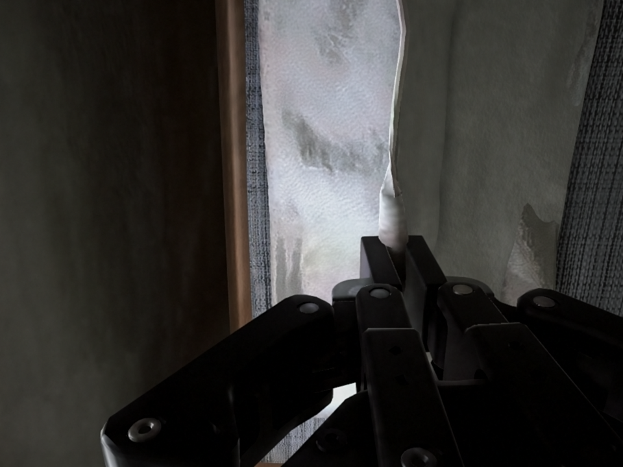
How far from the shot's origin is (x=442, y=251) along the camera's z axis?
0.25 m

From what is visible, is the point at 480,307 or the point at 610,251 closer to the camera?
the point at 480,307

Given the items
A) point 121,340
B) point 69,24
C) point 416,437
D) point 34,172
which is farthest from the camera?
point 121,340

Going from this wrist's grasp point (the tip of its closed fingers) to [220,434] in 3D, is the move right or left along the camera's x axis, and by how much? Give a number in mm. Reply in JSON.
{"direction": "left", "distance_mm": 42}

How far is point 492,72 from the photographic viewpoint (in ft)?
0.73

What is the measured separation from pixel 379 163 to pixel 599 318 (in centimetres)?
15.6

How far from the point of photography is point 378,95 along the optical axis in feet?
0.81

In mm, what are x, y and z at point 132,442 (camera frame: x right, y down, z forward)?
(-29, 34, 83)

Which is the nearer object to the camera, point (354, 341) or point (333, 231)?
point (354, 341)

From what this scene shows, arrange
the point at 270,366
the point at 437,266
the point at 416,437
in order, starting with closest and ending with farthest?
1. the point at 416,437
2. the point at 270,366
3. the point at 437,266

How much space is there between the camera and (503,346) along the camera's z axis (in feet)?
0.32

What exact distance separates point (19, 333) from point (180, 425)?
18.8 centimetres

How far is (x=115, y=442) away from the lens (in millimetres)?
83

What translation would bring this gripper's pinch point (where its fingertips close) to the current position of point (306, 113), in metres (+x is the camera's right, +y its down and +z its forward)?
(-0.029, -0.070, 0.083)

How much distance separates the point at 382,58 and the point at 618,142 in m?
0.13

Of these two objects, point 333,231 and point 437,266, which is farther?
point 333,231

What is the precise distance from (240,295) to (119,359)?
10.6cm

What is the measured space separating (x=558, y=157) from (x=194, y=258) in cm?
34.8

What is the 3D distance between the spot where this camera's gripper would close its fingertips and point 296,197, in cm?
10.5

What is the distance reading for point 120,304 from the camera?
34.1 cm

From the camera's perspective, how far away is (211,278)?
567 millimetres

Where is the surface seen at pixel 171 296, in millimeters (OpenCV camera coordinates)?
(-120, 54, 441)

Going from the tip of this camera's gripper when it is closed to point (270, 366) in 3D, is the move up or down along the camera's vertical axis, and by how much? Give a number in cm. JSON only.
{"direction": "down", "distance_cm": 1.8}

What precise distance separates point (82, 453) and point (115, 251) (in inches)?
4.77

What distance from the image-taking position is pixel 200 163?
0.50 meters

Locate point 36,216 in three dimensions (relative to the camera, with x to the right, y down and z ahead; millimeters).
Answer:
(-130, -8, 243)

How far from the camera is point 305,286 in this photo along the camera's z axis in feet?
0.94
